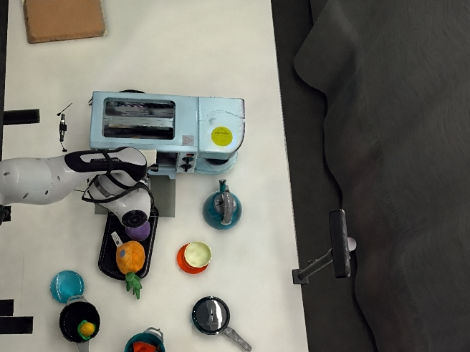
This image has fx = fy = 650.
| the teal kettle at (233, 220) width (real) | 0.12 m |
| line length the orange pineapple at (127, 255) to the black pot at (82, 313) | 0.21 m |
